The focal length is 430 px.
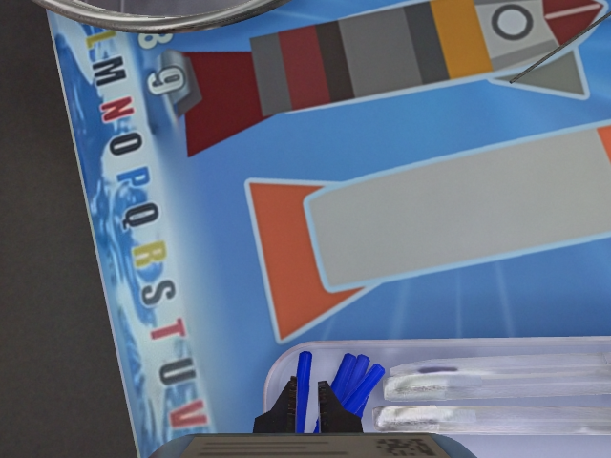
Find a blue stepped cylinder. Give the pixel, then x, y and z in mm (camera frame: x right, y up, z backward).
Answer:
(359, 393), at (23, -70, -185)

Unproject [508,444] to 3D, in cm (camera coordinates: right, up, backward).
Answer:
(8.8, -9.3, -18.8)

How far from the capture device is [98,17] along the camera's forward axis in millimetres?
222

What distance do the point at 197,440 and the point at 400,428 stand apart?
147mm

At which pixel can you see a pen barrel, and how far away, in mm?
(393, 385), 184 mm

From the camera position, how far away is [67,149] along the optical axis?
45.9 centimetres

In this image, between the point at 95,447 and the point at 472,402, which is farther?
the point at 95,447

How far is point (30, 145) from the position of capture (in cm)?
45.1

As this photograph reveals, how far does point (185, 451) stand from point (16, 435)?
0.462m

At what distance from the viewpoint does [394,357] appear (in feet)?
0.645

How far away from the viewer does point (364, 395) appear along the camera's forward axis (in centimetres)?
18.5

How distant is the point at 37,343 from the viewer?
0.416 metres

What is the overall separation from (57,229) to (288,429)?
1.297 feet

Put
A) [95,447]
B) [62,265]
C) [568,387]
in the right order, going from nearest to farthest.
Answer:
[568,387] → [95,447] → [62,265]

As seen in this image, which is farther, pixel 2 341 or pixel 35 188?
pixel 35 188

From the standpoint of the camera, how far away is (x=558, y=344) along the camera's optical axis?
0.626 ft

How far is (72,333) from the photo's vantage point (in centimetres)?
42.5

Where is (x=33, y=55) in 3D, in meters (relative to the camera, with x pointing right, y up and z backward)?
(-0.293, 0.187, -0.469)

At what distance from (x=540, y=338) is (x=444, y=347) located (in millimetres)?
39
